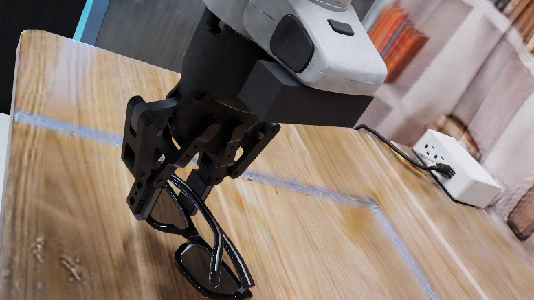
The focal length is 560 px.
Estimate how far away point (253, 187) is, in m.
0.643
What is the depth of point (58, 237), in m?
0.451
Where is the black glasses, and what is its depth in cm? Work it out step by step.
Location: (194, 252)
Edges: (173, 263), (222, 229)
Span in the image = √((222 − 173)² + (263 − 229)²) = 60 px
Physical span ≈ 4.5 cm
Depth = focal length × physical span ÷ span in the image = 560 × 4.5 ÷ 60 = 42.0 cm
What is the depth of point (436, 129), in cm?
101.0
